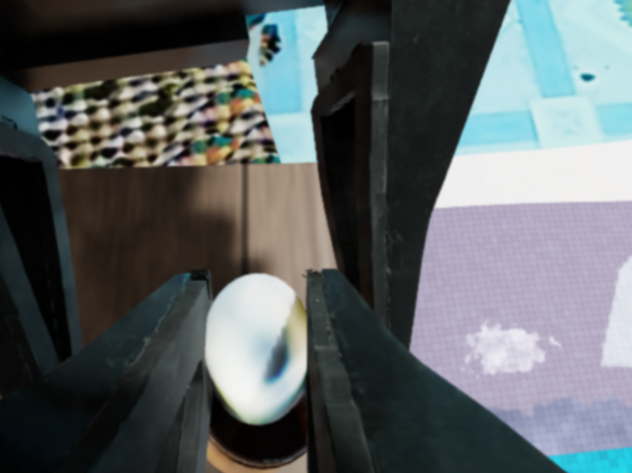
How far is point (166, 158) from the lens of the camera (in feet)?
1.89

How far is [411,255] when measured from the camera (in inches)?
4.12

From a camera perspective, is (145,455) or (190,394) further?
(190,394)

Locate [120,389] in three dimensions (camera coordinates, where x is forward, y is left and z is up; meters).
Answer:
(0.053, 0.017, -0.013)

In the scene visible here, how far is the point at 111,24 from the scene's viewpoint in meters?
0.12

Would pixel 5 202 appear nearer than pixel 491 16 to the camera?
No

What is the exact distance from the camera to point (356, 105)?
10.2 centimetres

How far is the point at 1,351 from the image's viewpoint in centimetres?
9.5

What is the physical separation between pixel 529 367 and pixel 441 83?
155 mm

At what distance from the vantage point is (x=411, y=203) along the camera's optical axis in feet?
0.33

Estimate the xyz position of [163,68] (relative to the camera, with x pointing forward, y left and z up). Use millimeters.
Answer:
(142, 36, 39)

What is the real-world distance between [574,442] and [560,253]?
0.07 metres

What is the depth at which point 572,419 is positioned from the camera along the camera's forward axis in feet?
0.70

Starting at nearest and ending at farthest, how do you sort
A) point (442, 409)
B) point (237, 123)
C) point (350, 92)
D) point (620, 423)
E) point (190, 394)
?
point (442, 409) < point (190, 394) < point (350, 92) < point (620, 423) < point (237, 123)

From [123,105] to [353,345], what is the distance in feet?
1.93

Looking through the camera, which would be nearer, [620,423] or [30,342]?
[30,342]

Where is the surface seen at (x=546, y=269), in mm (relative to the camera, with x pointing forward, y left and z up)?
(236, -88, -13)

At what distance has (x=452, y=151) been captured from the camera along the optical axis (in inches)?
3.86

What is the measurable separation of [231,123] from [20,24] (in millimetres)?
489

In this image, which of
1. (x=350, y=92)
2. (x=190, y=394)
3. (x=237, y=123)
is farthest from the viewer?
(x=237, y=123)

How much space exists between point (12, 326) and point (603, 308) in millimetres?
206

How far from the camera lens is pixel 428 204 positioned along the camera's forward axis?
0.10 meters

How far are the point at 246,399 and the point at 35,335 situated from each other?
3.9 centimetres
